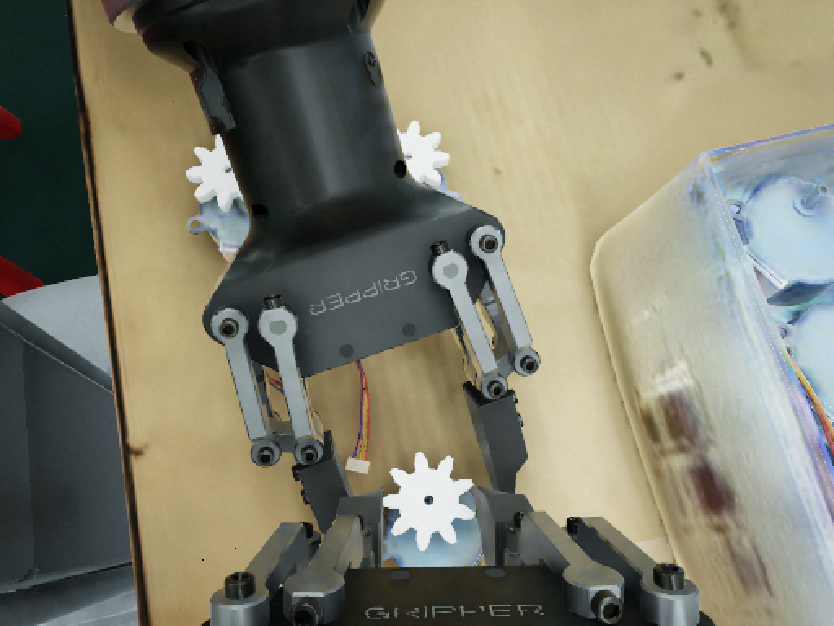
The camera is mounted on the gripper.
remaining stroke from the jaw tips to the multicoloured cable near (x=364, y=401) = 1.1 inches
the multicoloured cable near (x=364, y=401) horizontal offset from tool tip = left: 1.0 inches
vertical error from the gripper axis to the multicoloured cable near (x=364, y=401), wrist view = up: 1.1 inches
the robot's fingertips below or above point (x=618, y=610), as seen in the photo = above
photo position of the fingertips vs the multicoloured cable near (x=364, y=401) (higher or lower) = lower
